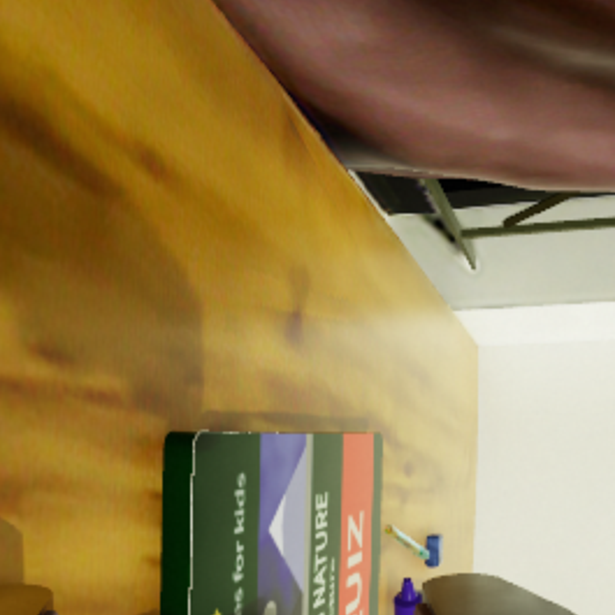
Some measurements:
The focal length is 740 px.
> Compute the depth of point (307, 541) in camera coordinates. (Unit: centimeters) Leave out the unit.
33.6
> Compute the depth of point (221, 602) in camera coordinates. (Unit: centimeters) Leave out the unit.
25.5
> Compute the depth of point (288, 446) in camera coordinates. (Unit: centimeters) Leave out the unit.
32.0
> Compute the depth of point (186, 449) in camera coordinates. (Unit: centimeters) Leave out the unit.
24.5
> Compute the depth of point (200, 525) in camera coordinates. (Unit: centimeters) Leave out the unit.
24.5
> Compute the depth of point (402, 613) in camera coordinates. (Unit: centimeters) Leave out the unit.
48.7
